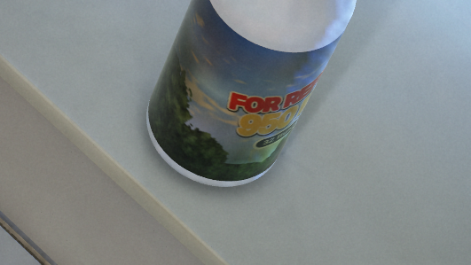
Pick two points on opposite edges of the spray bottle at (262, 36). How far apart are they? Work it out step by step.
Physical size ≈ 8.4 cm
Opposite edges: (190, 0), (325, 67)
Size in pixels = sqrt((325 - 190)^2 + (67 - 0)^2) = 151 px
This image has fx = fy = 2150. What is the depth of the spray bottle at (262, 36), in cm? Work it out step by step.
Distance = focal length * physical size / size in pixels = 2150 * 8.4 / 151 = 119.6 cm
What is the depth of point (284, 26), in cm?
115.7
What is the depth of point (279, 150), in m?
1.277
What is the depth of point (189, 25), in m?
1.210
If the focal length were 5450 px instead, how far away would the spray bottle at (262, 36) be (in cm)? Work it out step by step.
Distance = focal length * physical size / size in pixels = 5450 * 8.4 / 151 = 303.2 cm
